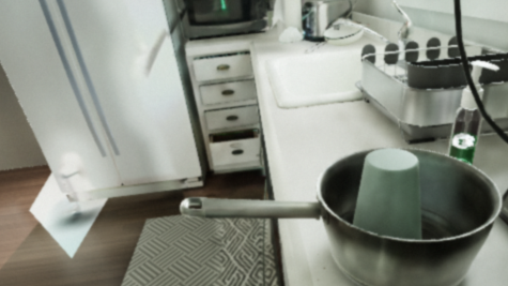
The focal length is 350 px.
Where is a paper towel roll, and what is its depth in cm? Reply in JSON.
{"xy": [282, 8], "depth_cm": 185.1}
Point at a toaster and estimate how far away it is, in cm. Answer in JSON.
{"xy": [325, 18], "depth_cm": 174.2}
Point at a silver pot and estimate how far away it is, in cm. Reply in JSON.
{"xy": [405, 268], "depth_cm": 33.9}
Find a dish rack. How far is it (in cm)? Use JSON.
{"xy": [419, 110], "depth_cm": 64.4}
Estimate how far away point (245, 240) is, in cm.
188.9
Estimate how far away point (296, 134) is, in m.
0.80
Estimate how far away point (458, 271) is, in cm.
35.4
